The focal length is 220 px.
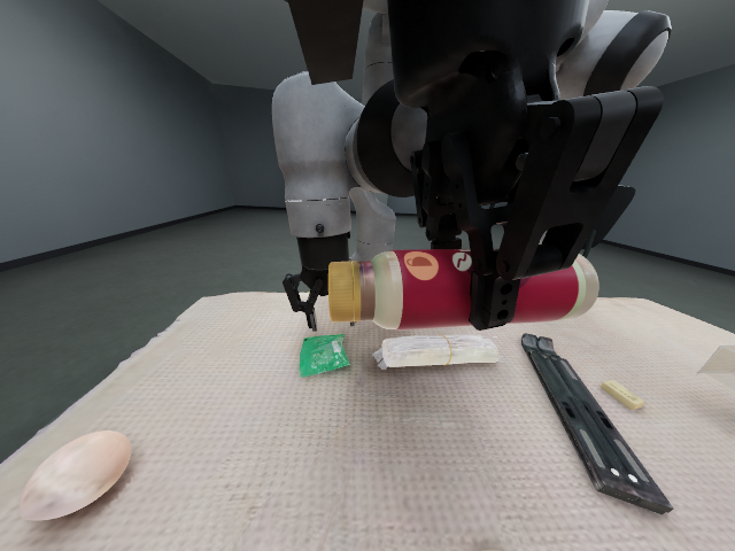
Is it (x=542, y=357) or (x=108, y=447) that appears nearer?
(x=108, y=447)

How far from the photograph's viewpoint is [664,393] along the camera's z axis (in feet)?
1.232

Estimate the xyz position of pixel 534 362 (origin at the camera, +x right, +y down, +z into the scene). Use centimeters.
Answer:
(31.8, 16.5, 41.0)

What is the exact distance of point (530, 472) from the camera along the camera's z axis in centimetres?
25.9

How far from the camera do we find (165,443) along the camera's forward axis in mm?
265

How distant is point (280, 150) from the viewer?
252 mm

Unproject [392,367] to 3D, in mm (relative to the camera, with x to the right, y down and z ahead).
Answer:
(45, 169, 393)

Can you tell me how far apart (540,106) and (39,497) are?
1.395ft

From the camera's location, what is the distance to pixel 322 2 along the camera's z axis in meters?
0.072

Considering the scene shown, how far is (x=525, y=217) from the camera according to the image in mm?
74

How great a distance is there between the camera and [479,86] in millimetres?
85

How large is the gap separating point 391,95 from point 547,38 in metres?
0.141

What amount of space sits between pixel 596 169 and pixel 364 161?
17.9 centimetres

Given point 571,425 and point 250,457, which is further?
point 571,425

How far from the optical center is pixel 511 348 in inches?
18.06

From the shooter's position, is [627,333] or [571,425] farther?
[627,333]

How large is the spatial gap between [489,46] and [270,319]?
0.536 m
